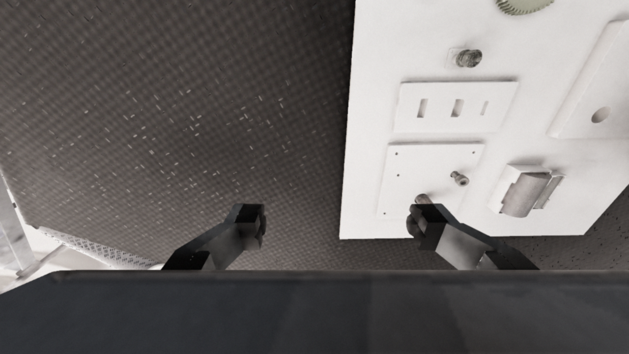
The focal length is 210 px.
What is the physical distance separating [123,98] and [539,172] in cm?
48.1

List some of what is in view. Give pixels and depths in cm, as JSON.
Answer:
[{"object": "small dark connector", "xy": [466, 58], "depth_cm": 17.6}, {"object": "large grey cylinder", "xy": [532, 185], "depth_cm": 23.9}, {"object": "thin grey rod", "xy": [554, 183], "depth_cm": 25.7}]

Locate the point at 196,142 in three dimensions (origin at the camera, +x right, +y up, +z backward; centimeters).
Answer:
(-14.1, 4.1, -24.6)

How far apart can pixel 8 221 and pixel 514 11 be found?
1.394 m

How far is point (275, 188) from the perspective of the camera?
0.281 metres

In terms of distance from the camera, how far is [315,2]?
0.599ft

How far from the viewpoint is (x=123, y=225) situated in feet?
1.020

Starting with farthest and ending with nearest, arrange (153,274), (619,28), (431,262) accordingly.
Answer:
(431,262) → (619,28) → (153,274)

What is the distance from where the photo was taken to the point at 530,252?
1.164 ft

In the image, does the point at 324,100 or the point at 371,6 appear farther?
the point at 324,100

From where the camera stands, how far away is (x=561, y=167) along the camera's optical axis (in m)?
0.263

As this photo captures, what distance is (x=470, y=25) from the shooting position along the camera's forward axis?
187 mm

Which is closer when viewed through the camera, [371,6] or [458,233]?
[458,233]

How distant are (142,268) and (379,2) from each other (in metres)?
0.488

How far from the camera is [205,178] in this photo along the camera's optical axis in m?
0.271

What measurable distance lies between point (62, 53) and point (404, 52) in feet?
1.082

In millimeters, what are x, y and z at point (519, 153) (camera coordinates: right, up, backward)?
(250, 29, -251)

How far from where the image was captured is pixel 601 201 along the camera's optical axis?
0.954ft
